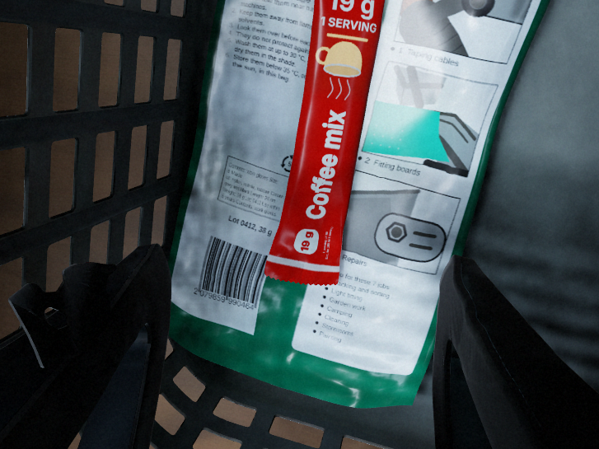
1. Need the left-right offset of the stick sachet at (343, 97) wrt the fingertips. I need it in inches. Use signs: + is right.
0.5
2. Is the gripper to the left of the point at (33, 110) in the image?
nope
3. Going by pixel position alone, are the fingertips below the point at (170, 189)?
yep
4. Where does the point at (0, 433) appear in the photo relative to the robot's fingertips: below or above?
below
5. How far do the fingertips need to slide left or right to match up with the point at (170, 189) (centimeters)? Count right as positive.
-6.7
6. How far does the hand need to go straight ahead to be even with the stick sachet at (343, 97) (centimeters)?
13.7
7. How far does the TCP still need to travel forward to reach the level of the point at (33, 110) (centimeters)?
6.6
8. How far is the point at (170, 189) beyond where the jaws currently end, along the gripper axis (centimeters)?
13.0
